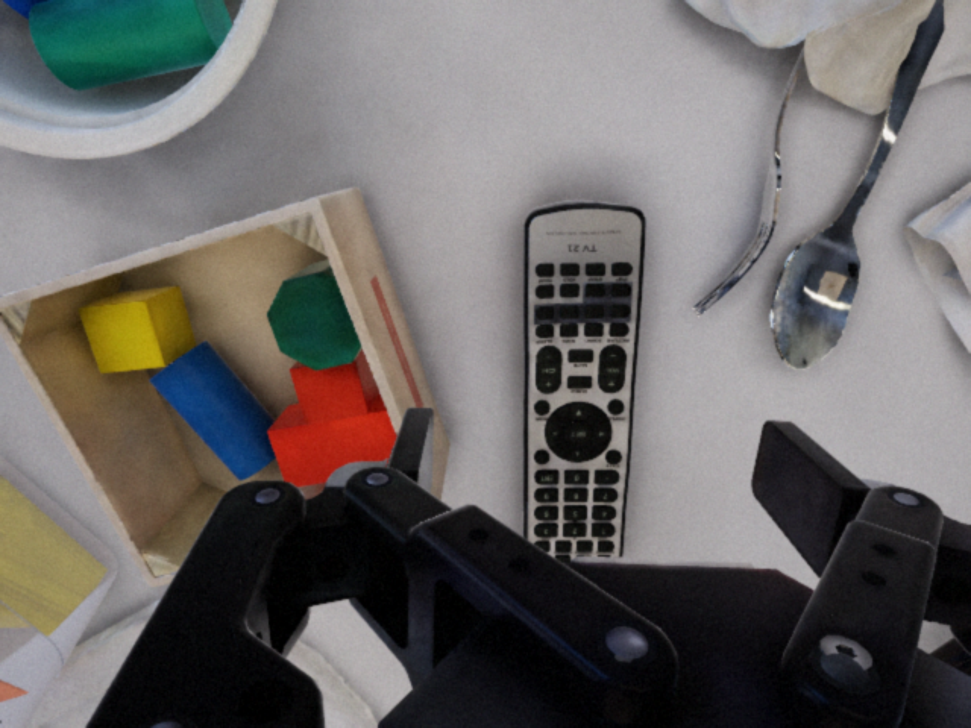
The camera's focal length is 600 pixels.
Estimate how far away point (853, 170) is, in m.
0.254
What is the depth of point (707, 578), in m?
0.092
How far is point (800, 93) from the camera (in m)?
0.244
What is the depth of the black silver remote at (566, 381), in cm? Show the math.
Real span ≈ 4.9 cm
Opposite edges: (523, 381), (635, 381)
Span in the image = 635 − 523 = 112 px
Depth = focal length × real span / span in the image = 600 × 4.9 / 112 = 26.2 cm
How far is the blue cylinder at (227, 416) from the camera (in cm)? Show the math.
Real span ≈ 6.0 cm
Opposite edges: (176, 359), (270, 463)
Span in the image = √((270 − 176)² + (463 − 359)²) = 140 px
Depth = focal length × real span / span in the image = 600 × 6.0 / 140 = 25.7 cm
